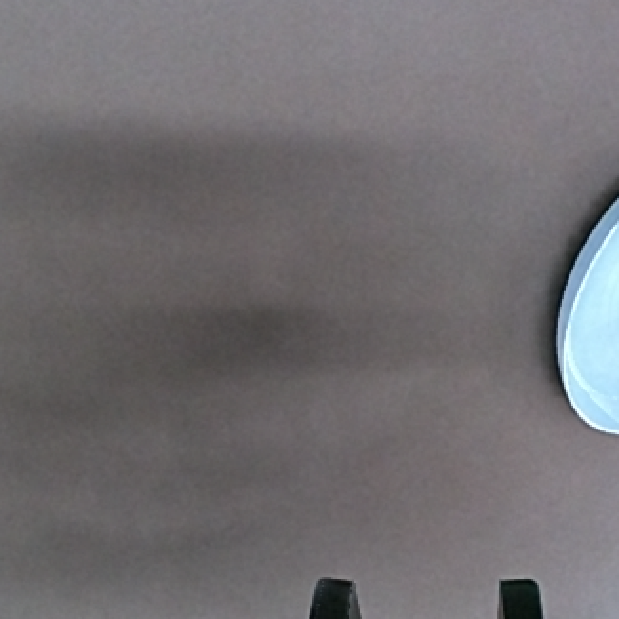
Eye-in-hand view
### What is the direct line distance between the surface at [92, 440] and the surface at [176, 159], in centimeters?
14.7 centimeters

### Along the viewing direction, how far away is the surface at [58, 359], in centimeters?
23.4 centimeters

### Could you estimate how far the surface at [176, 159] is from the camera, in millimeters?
198 millimeters

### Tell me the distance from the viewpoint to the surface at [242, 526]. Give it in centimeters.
30.3 centimeters

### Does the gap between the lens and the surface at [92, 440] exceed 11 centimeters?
yes

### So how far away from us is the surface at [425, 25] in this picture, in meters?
0.182 meters

